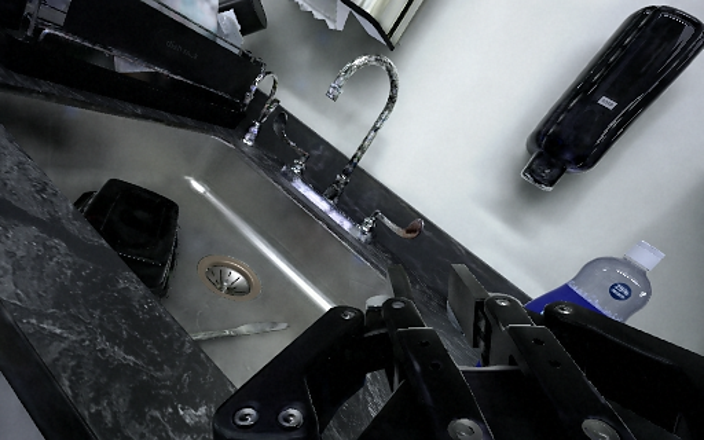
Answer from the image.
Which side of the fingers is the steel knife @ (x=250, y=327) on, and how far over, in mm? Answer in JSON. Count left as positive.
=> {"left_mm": 188}
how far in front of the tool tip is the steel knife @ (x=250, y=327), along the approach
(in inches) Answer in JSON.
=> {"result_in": 11.7}
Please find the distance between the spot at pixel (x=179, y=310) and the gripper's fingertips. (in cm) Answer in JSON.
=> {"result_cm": 41.3}
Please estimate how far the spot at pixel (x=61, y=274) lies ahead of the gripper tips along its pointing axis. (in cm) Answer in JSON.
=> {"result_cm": 7.0}
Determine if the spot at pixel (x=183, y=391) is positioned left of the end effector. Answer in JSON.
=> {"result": true}
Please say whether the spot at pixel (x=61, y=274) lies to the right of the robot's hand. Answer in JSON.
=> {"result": false}
